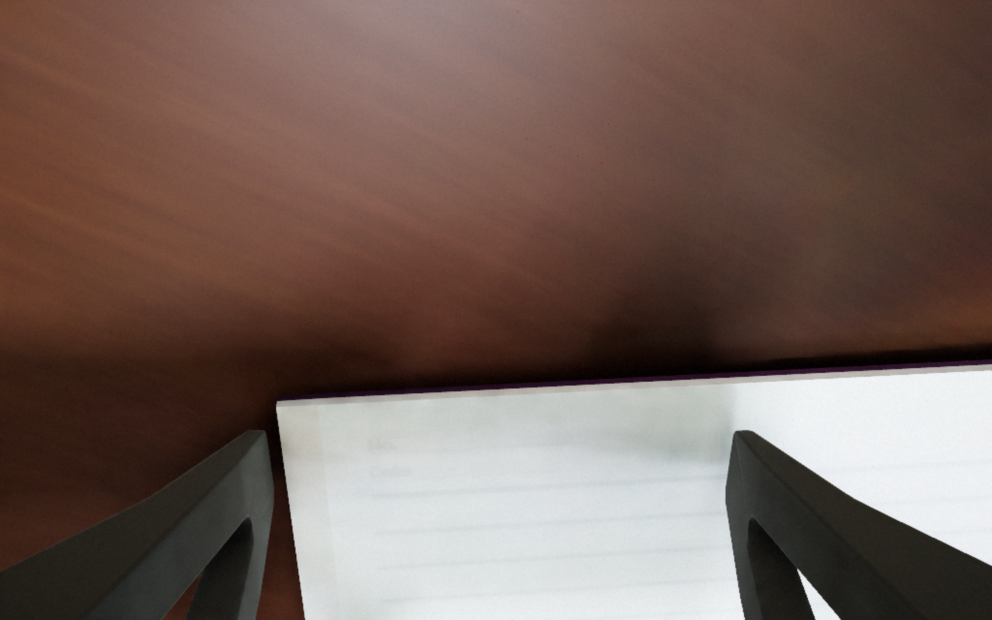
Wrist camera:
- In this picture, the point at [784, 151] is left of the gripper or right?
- The answer is right.
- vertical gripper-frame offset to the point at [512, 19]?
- Go 2.7 in up.
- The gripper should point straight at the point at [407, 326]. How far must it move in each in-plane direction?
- Just 0.6 in left and 0.9 in up.
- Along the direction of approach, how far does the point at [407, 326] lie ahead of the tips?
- About 0.2 in, forward only.
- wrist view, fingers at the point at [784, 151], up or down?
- Move the hand up.
